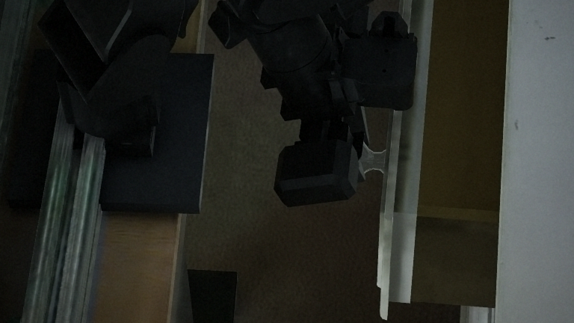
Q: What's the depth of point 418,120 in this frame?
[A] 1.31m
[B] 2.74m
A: [A] 1.31m
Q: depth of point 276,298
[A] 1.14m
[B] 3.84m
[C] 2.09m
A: [C] 2.09m
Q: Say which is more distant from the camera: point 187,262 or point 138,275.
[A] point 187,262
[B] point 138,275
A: [A] point 187,262
